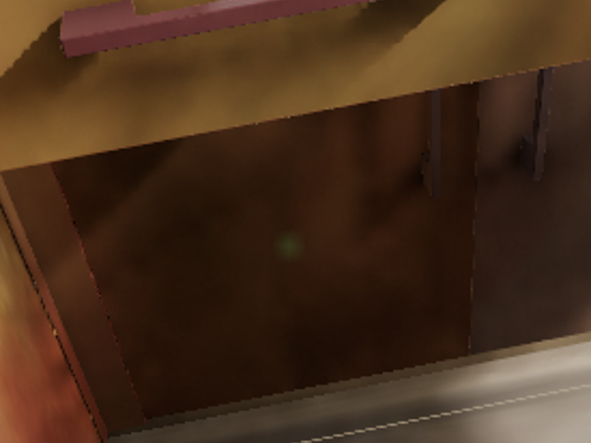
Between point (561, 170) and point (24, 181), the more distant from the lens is point (561, 170).
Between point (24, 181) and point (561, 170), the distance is 54.8 cm.
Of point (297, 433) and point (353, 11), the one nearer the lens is point (353, 11).
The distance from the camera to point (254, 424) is 109.8 cm.
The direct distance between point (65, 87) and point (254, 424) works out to 78.7 cm.
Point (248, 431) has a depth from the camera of 109.0 cm.
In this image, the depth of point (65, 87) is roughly 39.6 cm.
